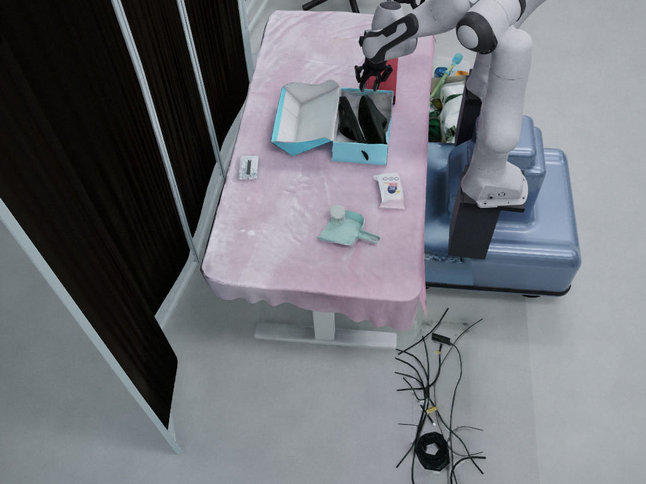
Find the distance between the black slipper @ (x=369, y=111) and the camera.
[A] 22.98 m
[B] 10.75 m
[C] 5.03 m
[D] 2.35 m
D
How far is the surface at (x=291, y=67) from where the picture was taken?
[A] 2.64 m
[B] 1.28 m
A
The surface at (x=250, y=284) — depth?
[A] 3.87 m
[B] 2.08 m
B
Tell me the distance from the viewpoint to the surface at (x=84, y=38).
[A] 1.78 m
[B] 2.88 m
A
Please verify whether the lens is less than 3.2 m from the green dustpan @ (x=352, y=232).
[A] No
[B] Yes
B
